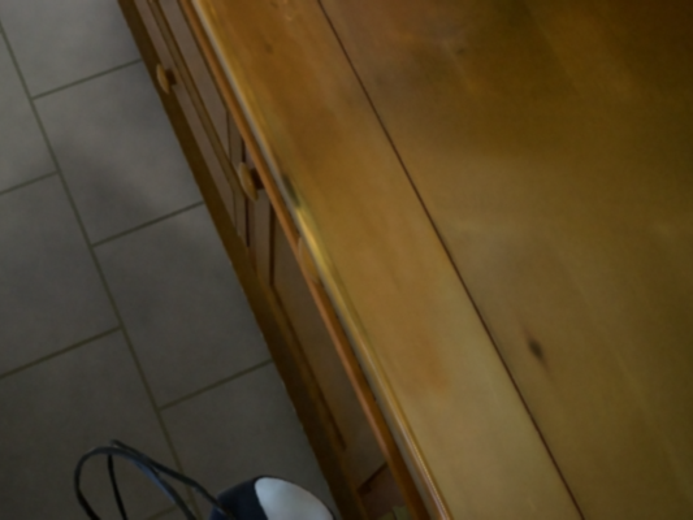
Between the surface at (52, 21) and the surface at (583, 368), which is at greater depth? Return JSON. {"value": "surface at (52, 21)"}
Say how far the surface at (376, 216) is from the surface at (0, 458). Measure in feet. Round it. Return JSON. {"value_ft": 3}
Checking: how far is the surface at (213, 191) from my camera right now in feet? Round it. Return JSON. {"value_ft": 5}
